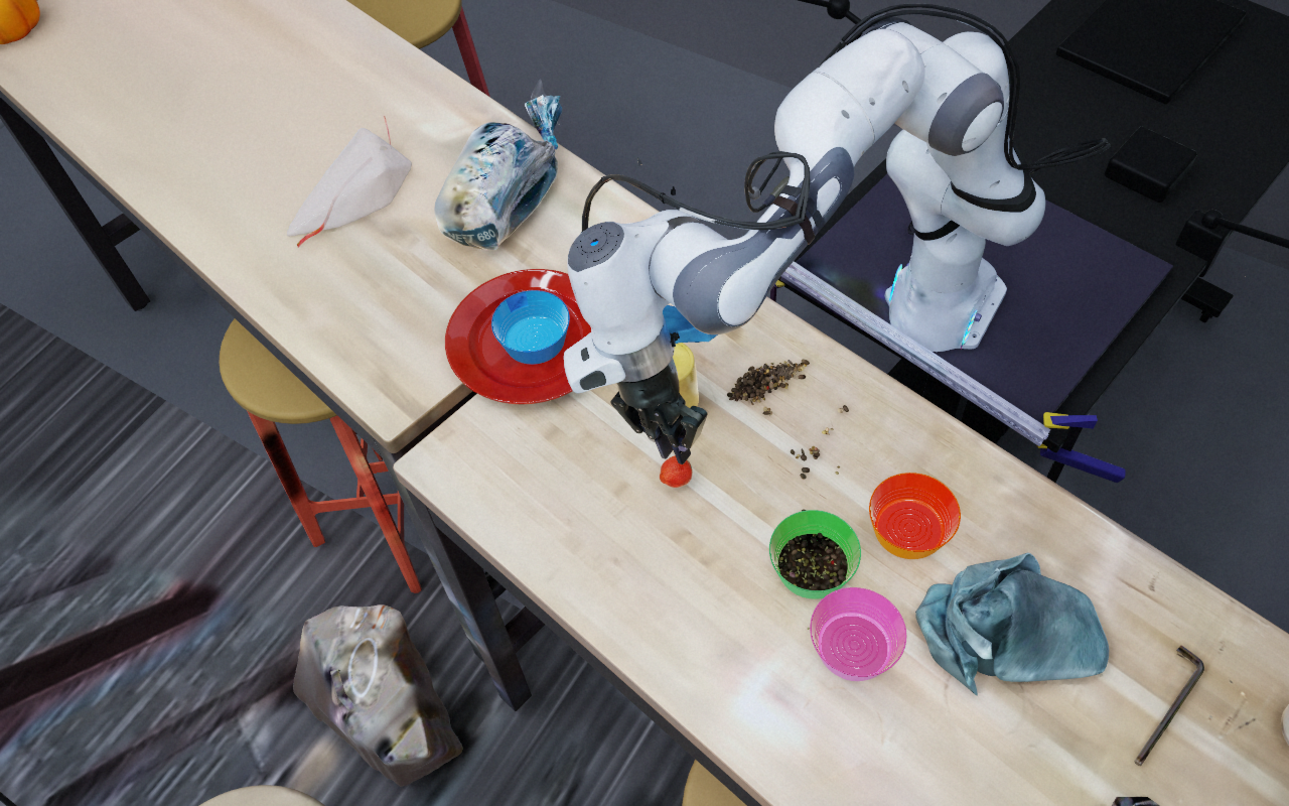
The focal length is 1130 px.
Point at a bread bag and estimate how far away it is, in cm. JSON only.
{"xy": [505, 165], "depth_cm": 182.8}
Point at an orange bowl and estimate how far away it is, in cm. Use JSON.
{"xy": [917, 500], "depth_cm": 155.4}
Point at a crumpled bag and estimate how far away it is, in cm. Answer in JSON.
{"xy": [397, 711], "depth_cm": 222.9}
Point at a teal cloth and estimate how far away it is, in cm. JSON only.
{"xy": [993, 627], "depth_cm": 137.1}
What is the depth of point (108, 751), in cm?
239.4
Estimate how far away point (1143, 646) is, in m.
1.43
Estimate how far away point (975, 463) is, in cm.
158.7
